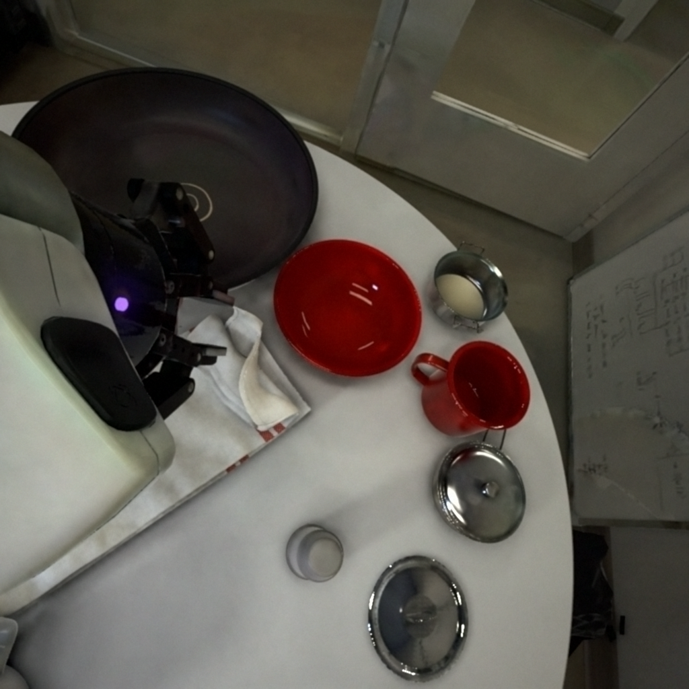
distance from the round steel lid at [490, 476] to the small steel pan at [438, 469]? Reply in plain English.
=> roughly 51 mm
Estimate depth: the small steel pan at [438, 469]. Reply in plain English.
=> Around 431 mm.
For the small shaker at [310, 544] and the red mug at [486, 369], which is farther from the camera? Reply in plain English.
=> Farther: the red mug
For this image, determine the depth of the round steel lid at [490, 476]. Reply in plain English.
=> 419 mm.
what is distance of the red bowl at [321, 283] to the camera
Reply in plain English.
=> I'd estimate 485 mm.
Using depth, how far is the red mug at [486, 369] from the red bowl at [321, 283]? Reply in plain English.
=> About 212 mm apart.
Figure out whether point [373, 657] or point [29, 74] is nearer the camera. Reply in plain English.
=> Pretty sure it's point [373, 657].
What's the range from the camera to point [666, 164]? Reply in plain English.
=> About 1360 mm.
